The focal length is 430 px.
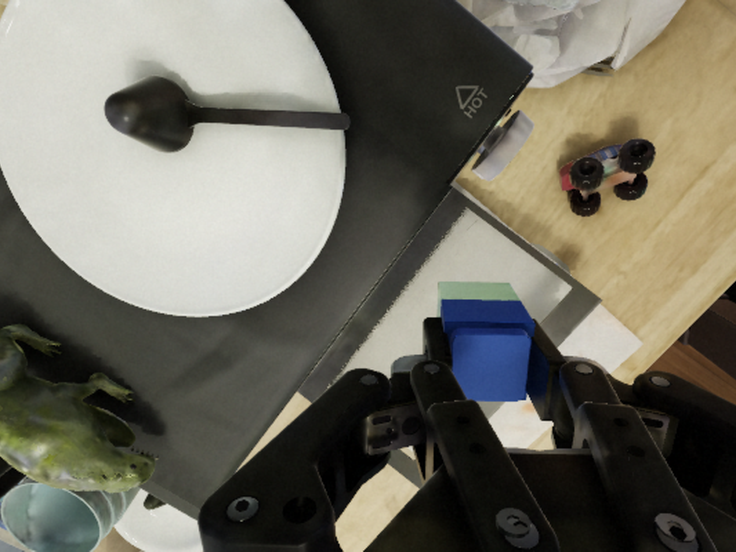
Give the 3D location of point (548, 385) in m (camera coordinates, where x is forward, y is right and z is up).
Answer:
(0.130, 0.057, -0.034)

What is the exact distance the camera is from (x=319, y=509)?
7.7 cm

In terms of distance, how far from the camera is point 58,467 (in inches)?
9.10

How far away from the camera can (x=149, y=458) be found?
26.7cm

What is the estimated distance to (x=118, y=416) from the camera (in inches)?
11.24

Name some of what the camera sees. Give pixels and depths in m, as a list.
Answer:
- green toy animal (60, 454): 0.232 m
- black scoop (144, 116): 0.191 m

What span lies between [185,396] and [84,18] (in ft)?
0.681

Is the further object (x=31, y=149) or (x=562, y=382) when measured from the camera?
(x=31, y=149)

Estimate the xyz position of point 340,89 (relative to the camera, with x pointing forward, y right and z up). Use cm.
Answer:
(20.9, -1.3, 9.1)

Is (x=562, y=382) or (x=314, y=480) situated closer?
(x=314, y=480)

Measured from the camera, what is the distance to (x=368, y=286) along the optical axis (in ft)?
0.784

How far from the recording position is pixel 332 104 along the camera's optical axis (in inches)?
7.41

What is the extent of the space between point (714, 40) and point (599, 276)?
8.94 inches

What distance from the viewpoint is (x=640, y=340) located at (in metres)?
0.444

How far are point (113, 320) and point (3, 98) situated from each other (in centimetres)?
12.4

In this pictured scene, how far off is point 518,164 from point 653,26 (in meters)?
0.149

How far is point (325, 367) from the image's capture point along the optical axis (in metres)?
0.459
